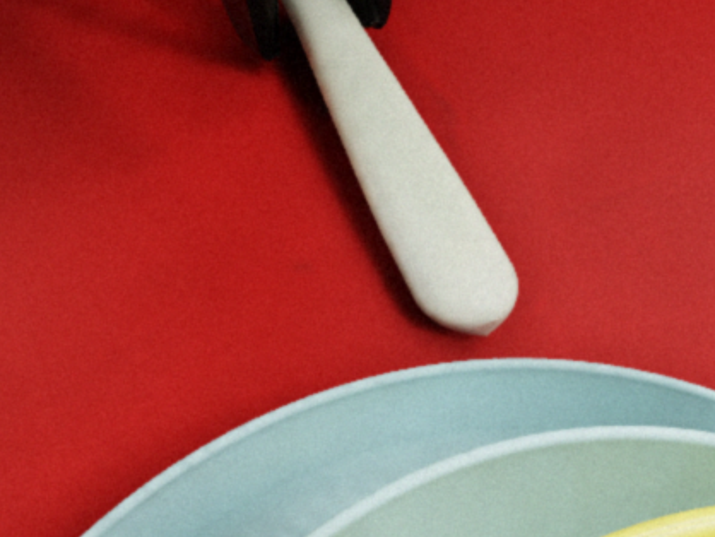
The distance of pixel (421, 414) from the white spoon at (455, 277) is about 3 centimeters.
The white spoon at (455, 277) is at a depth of 18 centimeters.
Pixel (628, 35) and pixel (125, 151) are 12 centimeters apart.
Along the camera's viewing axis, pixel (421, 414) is 15 centimeters out.
